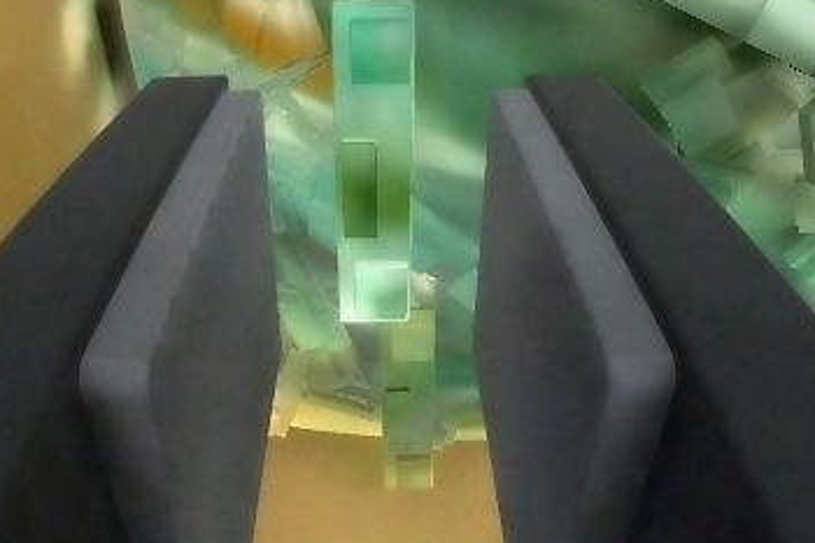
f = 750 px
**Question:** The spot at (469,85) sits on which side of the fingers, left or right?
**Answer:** right

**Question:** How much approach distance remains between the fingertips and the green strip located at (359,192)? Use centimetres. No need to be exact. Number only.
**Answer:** 2

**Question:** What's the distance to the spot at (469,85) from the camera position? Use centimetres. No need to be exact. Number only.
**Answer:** 8

